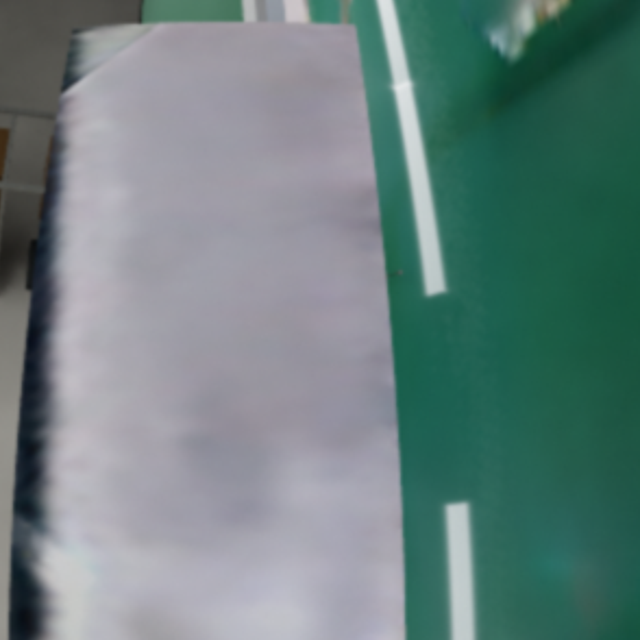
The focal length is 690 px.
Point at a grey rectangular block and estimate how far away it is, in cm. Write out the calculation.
Pixel: (210, 297)
Edges: (17, 441), (397, 441)
Size in the image = 397 - 17 = 380 px
True size ≈ 7.8 cm
Depth = focal length · true size / size in the image = 690 · 7.8 / 380 = 14.2 cm
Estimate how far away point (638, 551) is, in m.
0.27
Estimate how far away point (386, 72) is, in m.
0.52
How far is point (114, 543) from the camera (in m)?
0.13
